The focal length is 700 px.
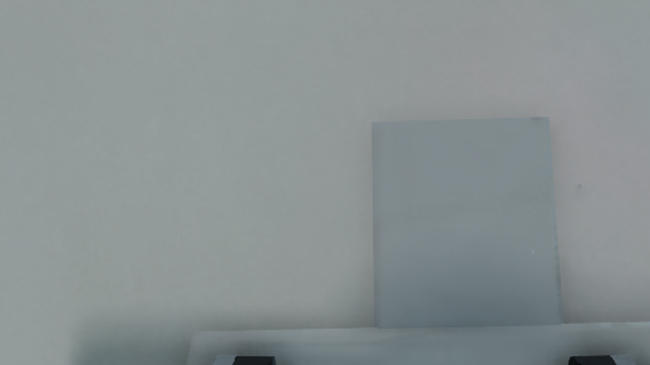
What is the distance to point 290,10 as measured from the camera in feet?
0.721

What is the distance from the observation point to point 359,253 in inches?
7.75

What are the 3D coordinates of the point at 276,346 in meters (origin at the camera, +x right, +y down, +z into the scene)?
(-0.013, 0.045, 0.191)

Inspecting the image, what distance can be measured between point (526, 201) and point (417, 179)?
0.103 ft

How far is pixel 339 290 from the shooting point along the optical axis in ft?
0.639

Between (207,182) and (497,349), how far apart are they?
0.096 m

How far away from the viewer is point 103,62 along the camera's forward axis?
22.3 centimetres

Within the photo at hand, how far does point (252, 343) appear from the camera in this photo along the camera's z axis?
19.2 cm

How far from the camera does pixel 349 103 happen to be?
209 millimetres

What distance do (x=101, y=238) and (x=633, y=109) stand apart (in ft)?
0.522

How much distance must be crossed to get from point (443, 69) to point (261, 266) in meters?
0.079

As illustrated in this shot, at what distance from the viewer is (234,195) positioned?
20.6 centimetres

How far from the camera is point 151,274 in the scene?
0.203m

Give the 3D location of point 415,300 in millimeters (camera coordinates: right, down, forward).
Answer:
(25, 33, 190)

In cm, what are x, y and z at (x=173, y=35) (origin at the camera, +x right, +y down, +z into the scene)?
(-4.6, -4.5, 22.2)

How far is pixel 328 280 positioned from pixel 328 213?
19 mm

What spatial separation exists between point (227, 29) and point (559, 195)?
0.112 meters

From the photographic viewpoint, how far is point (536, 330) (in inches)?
7.21
